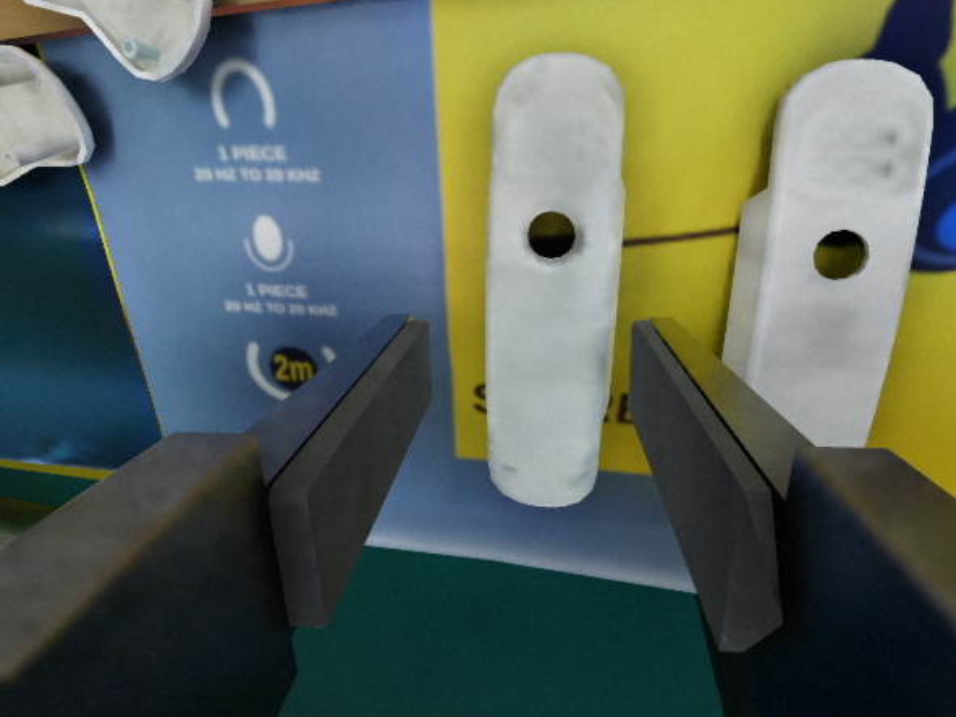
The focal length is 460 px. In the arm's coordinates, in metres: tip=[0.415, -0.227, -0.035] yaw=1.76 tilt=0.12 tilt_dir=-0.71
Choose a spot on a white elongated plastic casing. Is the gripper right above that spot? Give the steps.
White elongated plastic casing: pixel (539, 386)
Where the gripper would land: (535, 331)
Error right in the picture ~ 0.001 m
Error up in the picture ~ -0.011 m
Picture right, in the arm's axes = (cos(yaw), sin(yaw)) = (cos(1.76), sin(1.76)) = (-0.188, 0.982)
Picture up, in the arm's axes = (-sin(yaw), cos(yaw)) = (-0.982, -0.188)
Move = error right * picture right + error up * picture up = 0.001 * (-0.188, 0.982) + (-0.011) * (-0.982, -0.188) = (0.011, 0.003) m
Target = tip + move = (0.415, -0.227) + (0.011, 0.003) = (0.426, -0.224) m
Length of the move = sqrt(0.011**2 + 0.003**2) = 0.011 m
Lined up (within 0.02 m)? 0.011 < 0.02, so yes
